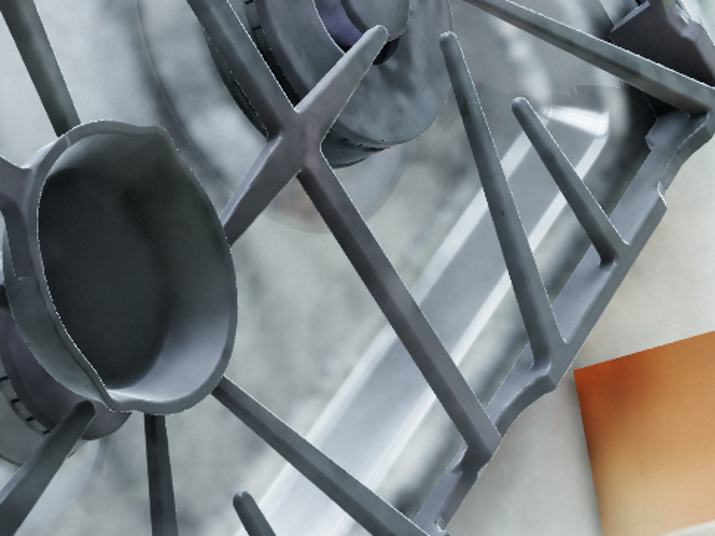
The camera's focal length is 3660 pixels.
**Does the small black pan seen at (106, 264) lie beyond 2 feet of the camera?**
Yes

**the surface at (40, 3) vs the surface at (661, 279), which is further away**
surface at (661, 279)

**Tell me which of the surface at (529, 19) and the surface at (77, 380) is more distant from the lens.**
surface at (529, 19)

**I'd like the distance from the camera to the surface at (608, 443). Answer in feet. Just the number.**
4.6

**What's the camera depth reading for the surface at (420, 482)? Answer in feet. Just the number.**
4.3

**Give me the range from the camera to the surface at (459, 233). Answer in feet. Just the number.**
4.6

